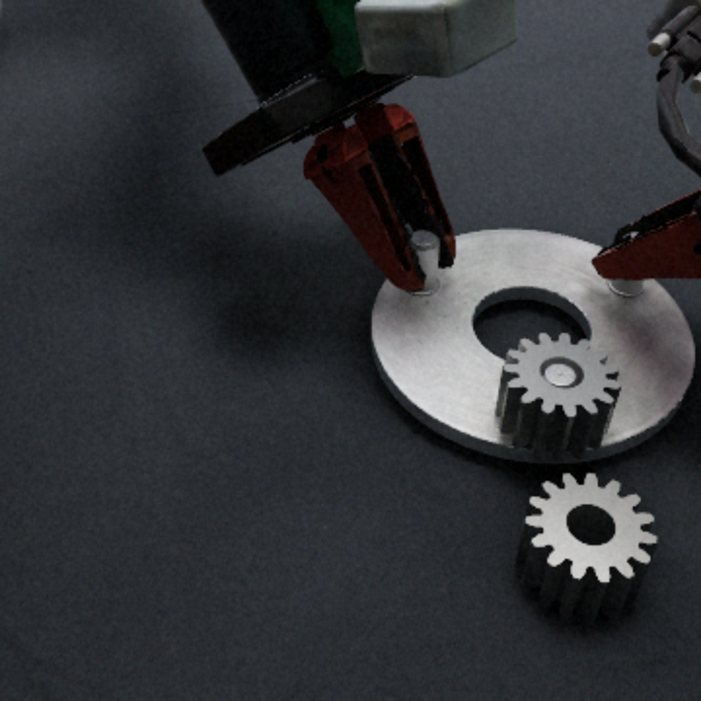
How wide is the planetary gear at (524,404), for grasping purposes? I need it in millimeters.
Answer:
41 mm.
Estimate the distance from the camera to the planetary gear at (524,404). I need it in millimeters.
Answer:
284 mm.
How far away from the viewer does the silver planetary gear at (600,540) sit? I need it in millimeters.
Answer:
276 mm.
